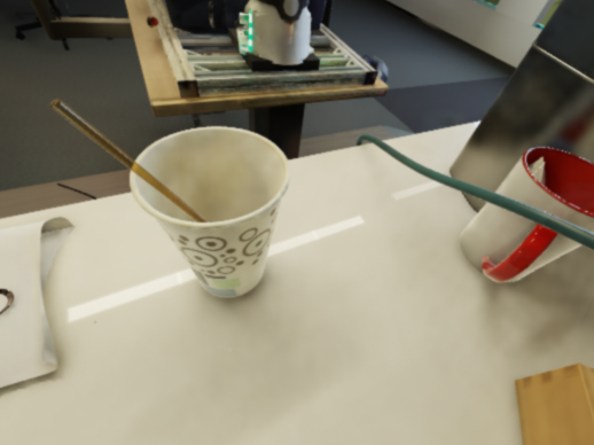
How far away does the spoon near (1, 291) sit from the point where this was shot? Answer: The camera is 21.6 centimeters from the spoon near (1, 291).
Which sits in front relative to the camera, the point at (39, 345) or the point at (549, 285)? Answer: The point at (39, 345), by the look of it.
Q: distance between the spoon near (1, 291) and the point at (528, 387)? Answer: Somewhere around 39.9 centimeters.
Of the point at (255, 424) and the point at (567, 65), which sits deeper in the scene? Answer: The more distant is the point at (567, 65).
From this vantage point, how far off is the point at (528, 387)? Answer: That's 19.4 centimeters.
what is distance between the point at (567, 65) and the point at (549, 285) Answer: approx 21.7 centimeters
